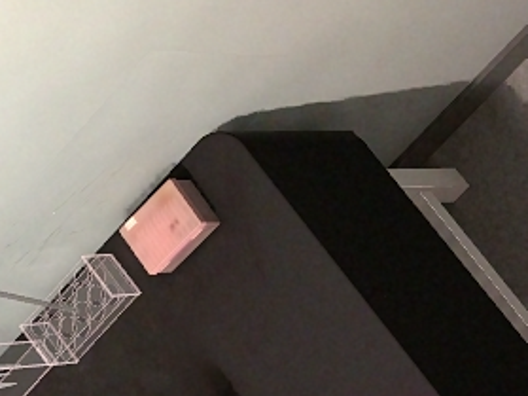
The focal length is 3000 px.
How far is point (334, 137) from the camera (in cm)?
446.7
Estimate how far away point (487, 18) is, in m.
4.58
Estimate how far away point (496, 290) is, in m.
4.67
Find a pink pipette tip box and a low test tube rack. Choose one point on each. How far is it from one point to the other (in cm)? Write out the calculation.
Pink pipette tip box: at (176, 209), depth ~ 424.6 cm
Low test tube rack: at (114, 283), depth ~ 432.0 cm
Difference in the image plane ~ 13.6 cm
Depth difference = 432.0 - 424.6 = 7.4 cm
Distance = sqrt(difference in the image plane**2 + depth difference**2) = sqrt(13.6**2 + 7.4**2) = 15.5 cm
